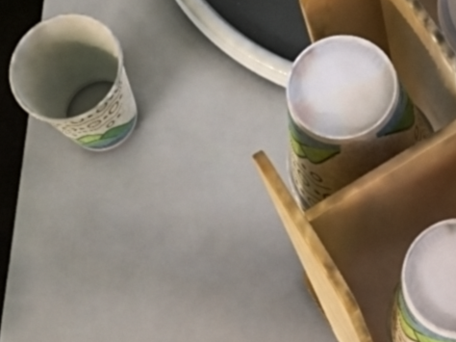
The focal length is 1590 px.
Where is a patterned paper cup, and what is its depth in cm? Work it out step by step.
Position in the image: (55, 77)
Edge pixels: (52, 125), (111, 28)
Span in the image = √((111 − 52)² + (125 − 28)²) = 114 px
Real span ≈ 8.6 cm
Distance from the camera = focal length × real span ÷ span in the image = 1590 × 8.6 ÷ 114 = 119.9 cm
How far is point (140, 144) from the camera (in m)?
1.299
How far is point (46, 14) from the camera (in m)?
1.362
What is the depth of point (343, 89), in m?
0.828
